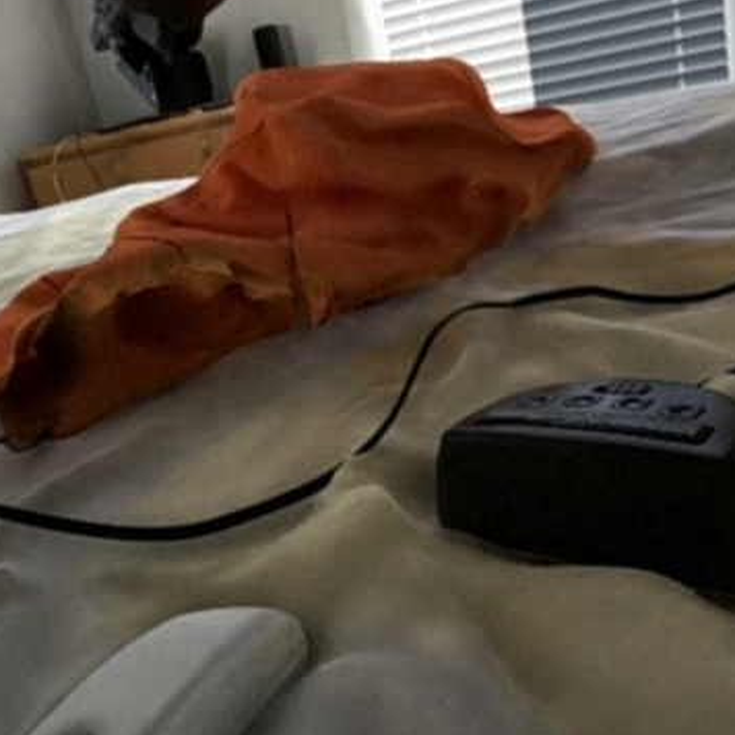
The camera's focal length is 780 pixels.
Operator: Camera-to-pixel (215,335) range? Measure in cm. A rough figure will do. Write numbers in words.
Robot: Forty-six centimetres
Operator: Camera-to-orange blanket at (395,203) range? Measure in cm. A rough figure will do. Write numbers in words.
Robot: Forty-seven centimetres
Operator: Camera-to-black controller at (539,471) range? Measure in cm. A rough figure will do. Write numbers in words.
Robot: Twenty-three centimetres
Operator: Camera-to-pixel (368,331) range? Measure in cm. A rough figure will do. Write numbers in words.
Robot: Forty-three centimetres
